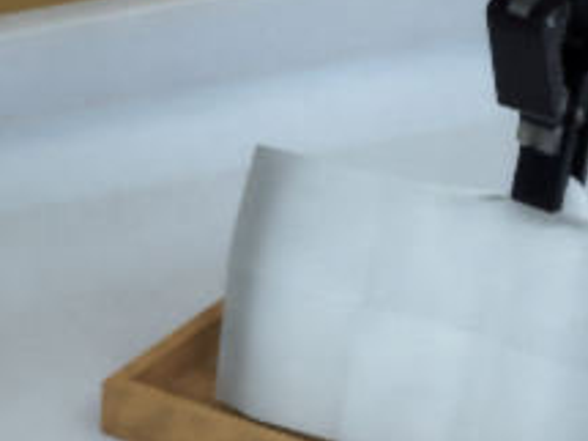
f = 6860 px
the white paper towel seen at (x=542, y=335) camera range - 2.8 metres.
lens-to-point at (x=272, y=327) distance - 2.9 metres.
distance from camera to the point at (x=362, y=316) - 2.9 metres.
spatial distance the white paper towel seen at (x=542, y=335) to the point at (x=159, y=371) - 0.2 metres.
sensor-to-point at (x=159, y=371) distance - 2.9 metres.
